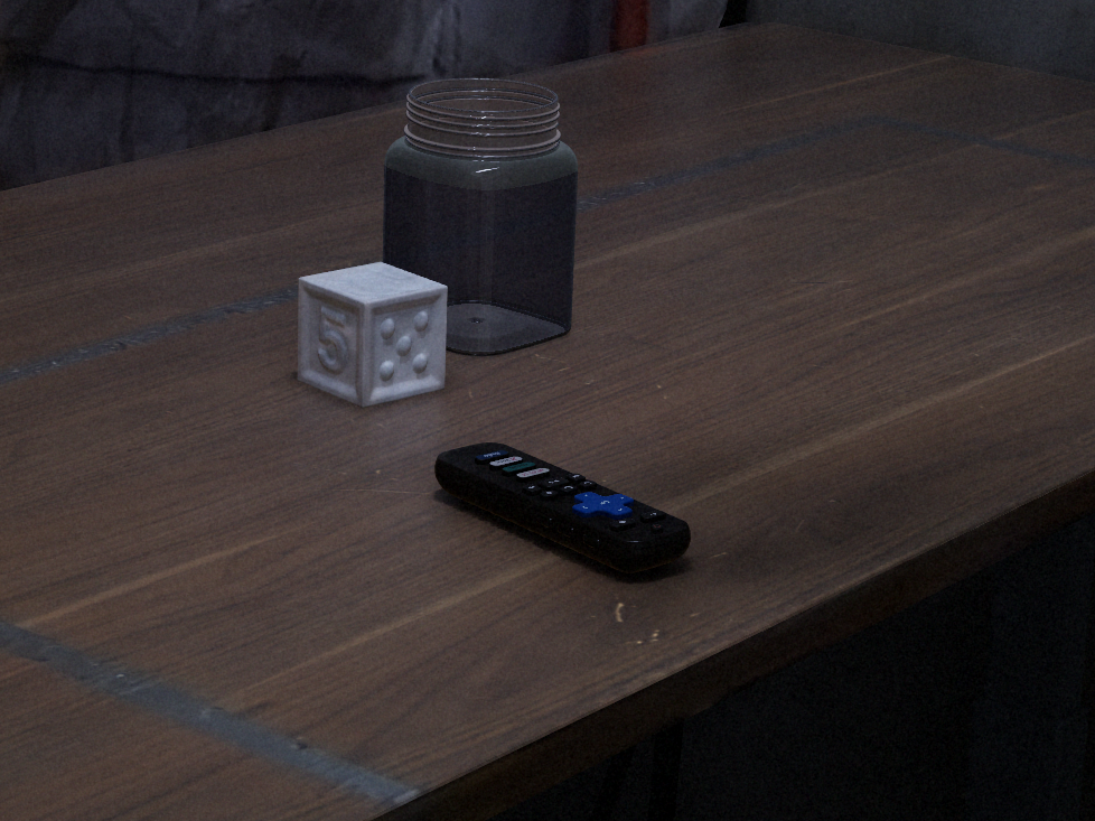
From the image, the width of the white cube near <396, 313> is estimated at 0.07m.
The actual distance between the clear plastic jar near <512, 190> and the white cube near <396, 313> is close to 0.11m.
